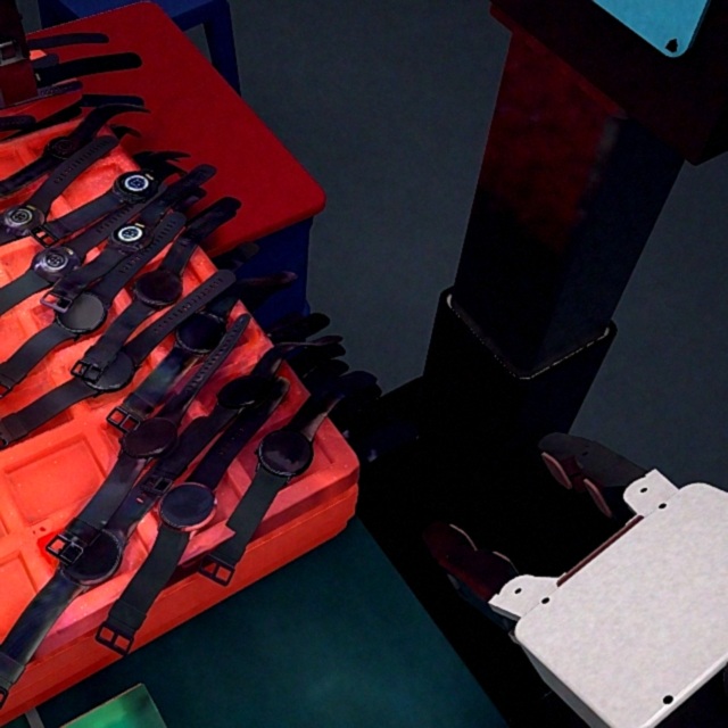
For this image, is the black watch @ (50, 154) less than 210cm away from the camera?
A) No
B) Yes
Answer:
B) Yes
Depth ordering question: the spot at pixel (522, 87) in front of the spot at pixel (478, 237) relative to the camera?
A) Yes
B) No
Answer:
A) Yes
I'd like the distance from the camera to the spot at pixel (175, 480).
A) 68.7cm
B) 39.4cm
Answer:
A) 68.7cm
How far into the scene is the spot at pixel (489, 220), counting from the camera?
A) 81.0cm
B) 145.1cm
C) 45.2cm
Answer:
A) 81.0cm
